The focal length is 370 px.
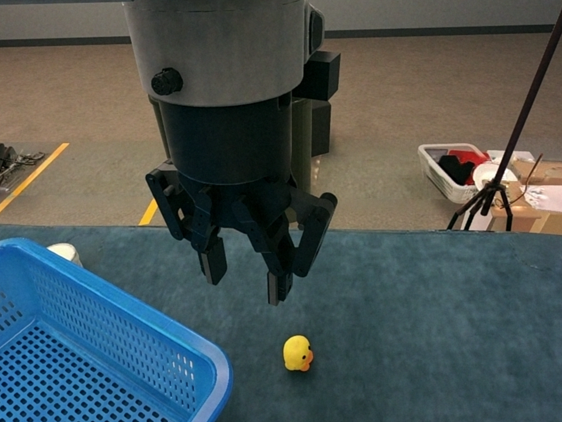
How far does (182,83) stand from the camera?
16.5 centimetres

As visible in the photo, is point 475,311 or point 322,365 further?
point 475,311

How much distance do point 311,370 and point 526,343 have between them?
0.804 ft

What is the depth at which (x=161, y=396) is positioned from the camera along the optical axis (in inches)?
14.94

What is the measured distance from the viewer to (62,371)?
1.346 feet

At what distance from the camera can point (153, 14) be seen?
0.152 metres

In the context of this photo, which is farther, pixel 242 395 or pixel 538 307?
pixel 538 307

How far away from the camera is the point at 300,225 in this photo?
0.751 ft

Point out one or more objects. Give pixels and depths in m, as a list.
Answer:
- small yellow toy duckling [299, 352]: 0.387 m
- blue basket [33, 279]: 0.435 m

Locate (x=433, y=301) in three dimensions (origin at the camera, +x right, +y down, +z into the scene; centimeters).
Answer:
(19.2, 11.4, 46.4)

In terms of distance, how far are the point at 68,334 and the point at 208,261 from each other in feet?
0.885

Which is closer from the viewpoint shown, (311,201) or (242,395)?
(311,201)

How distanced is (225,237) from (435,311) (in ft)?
1.016

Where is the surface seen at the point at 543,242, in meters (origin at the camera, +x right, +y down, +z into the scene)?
(0.381, 0.045, 0.535)

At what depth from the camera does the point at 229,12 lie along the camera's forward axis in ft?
0.486

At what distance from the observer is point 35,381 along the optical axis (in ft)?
1.319

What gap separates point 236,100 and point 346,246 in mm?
406

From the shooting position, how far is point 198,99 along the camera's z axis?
0.553ft
